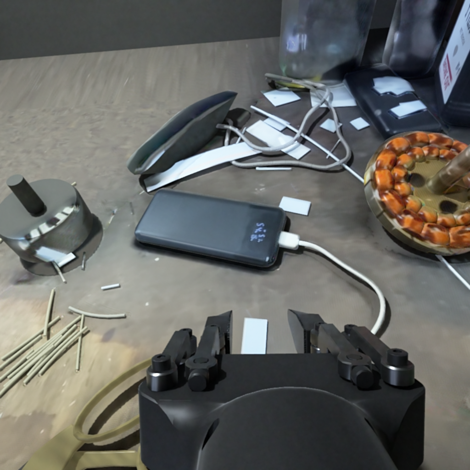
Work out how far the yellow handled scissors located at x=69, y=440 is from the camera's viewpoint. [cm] 23.4
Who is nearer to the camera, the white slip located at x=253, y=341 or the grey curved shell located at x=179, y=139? white slip
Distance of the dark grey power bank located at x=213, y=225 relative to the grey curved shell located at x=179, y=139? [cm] 11.0
